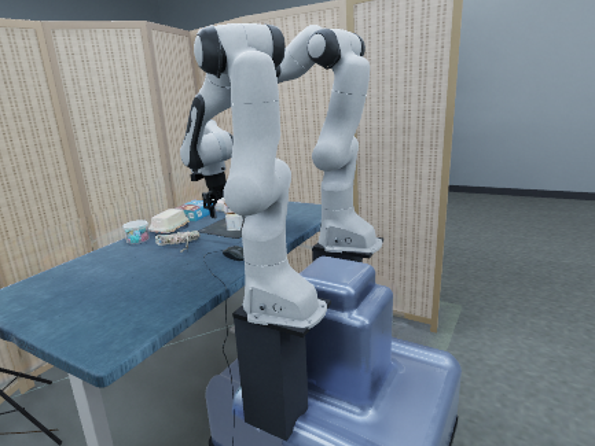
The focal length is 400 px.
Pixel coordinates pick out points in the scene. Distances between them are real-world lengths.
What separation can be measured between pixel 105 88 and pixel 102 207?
24.45 inches

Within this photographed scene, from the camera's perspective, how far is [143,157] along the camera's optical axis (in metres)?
2.121

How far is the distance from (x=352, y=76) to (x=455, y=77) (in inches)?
32.87

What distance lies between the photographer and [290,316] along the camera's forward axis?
0.993 m

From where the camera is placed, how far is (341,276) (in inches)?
47.90

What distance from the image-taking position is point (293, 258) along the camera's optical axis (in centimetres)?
256.9

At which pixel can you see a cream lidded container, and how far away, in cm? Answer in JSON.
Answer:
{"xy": [161, 221], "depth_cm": 168.0}

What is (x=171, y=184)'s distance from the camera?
88.51 inches

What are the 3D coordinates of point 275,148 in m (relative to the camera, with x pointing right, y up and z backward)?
(-0.052, 0.169, -0.911)

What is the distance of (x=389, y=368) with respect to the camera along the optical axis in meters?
1.368

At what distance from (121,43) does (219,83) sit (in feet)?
4.074

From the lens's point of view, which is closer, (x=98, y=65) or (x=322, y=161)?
(x=322, y=161)

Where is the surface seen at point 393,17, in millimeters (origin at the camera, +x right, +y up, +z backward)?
(433, 951, -1930)

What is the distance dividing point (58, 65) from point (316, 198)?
4.945ft

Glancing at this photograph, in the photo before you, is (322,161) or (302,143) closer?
(322,161)

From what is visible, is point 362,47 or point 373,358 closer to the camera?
point 373,358

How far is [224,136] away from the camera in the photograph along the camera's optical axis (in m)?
1.250

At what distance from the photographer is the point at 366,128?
2.147 metres
